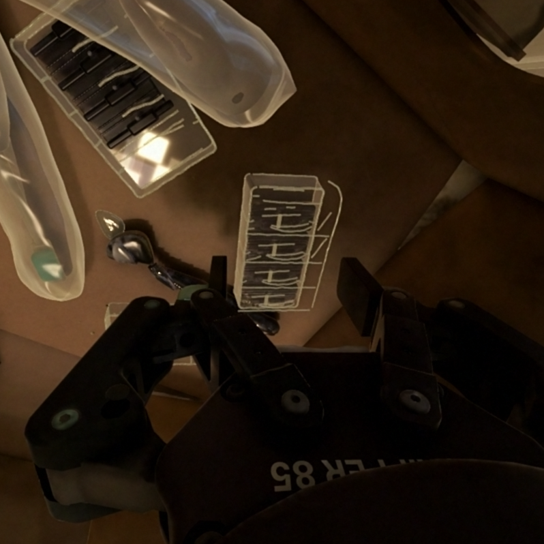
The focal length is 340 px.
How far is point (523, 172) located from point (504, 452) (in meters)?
0.125

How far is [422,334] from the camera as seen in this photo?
0.101m

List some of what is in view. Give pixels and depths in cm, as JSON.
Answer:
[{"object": "razor", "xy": [128, 249], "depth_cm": 17.0}]

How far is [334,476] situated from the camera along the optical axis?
0.219ft

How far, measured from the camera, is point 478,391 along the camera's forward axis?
11.7 centimetres

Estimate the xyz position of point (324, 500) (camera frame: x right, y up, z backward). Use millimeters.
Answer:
(6, -26, -40)

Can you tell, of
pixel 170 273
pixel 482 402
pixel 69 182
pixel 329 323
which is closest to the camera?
pixel 482 402

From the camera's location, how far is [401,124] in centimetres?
17.8

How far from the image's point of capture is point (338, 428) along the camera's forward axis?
0.253 feet

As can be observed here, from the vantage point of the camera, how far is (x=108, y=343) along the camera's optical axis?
0.092 m

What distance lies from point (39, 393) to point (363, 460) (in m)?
0.242

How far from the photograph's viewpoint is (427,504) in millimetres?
37

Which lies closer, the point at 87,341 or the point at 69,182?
the point at 69,182

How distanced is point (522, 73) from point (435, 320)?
7.7 cm

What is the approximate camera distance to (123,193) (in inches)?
6.57

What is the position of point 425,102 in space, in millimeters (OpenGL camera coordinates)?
(68, 76, -154)

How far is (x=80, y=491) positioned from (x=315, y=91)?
17.2 centimetres

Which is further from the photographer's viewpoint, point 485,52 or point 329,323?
point 329,323
